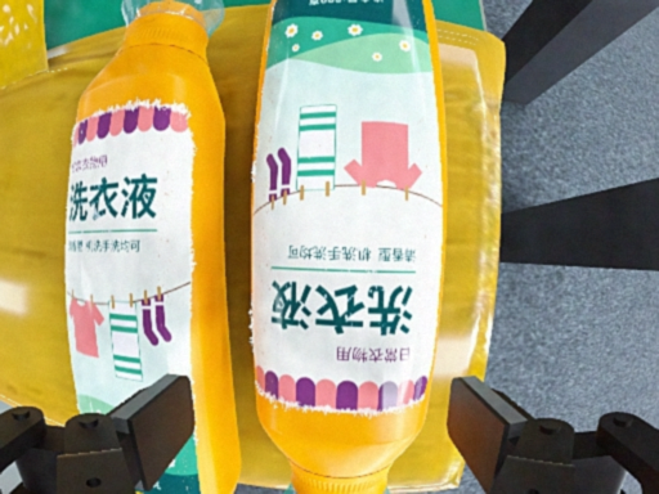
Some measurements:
The z-distance from the camera to pixel column 507, row 290 is 35.2 in.
Of pixel column 550, row 108 and pixel column 187, row 465, the shallower in depth is pixel column 187, row 465.
The camera sees pixel column 352, row 75 at a depth of 4.8 in.
The estimated depth of the orange bottle near column 343, row 165 from the camera is 4.8 in.
